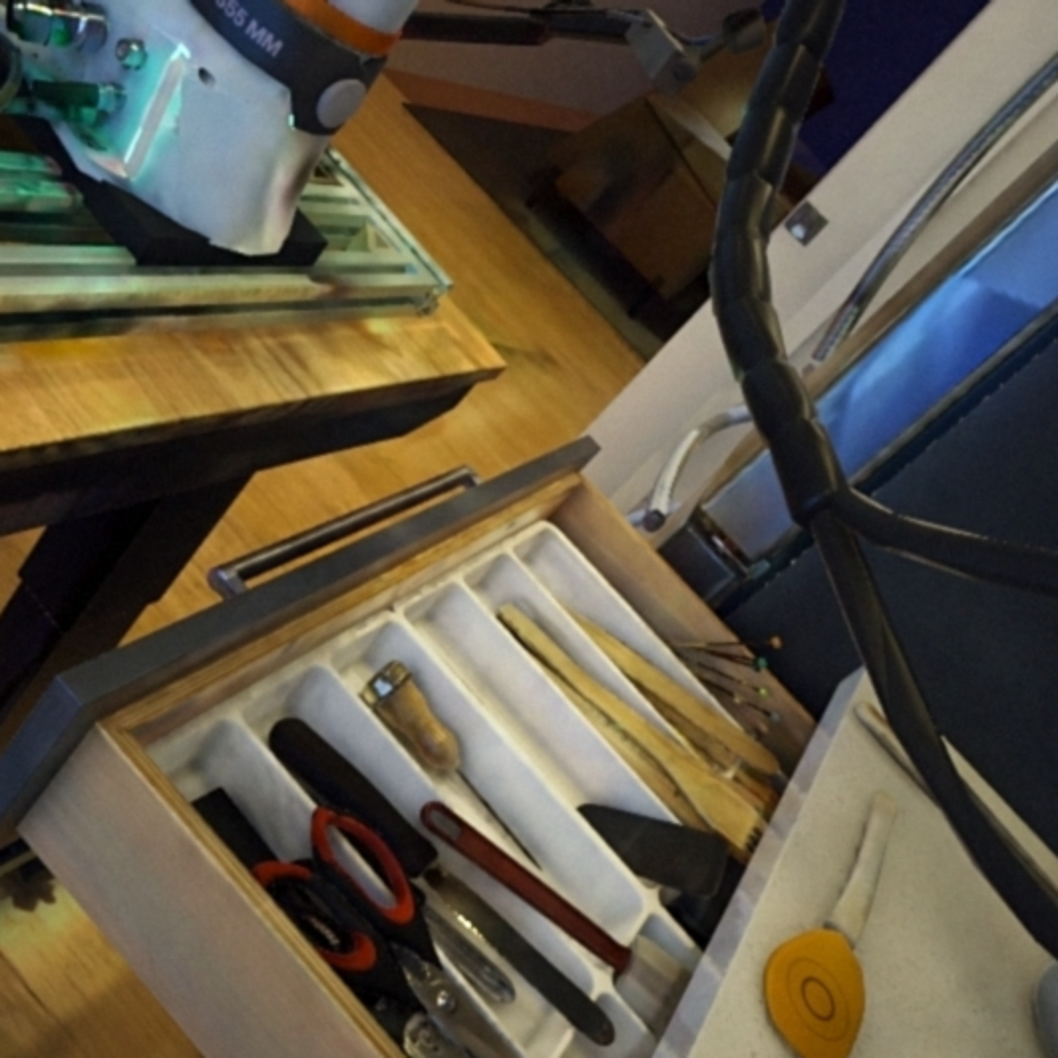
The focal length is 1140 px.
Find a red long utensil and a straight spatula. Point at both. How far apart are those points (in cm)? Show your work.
Red long utensil: pixel (643, 993), depth ≈ 72.0 cm
Straight spatula: pixel (315, 750), depth ≈ 71.3 cm
Gap in the image plane ≈ 25.9 cm
Depth gap = 72.0 − 71.3 = 0.7 cm
Distance = √(gap in the image plane² + depth gap²) = √(25.9² + 0.7²) = 25.9 cm
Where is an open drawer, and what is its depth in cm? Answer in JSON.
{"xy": [80, 804], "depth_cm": 56.9}
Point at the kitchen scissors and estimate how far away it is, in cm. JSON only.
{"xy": [364, 915], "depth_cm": 61.8}
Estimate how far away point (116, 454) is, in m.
0.636
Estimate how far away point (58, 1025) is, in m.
1.299
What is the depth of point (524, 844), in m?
0.810
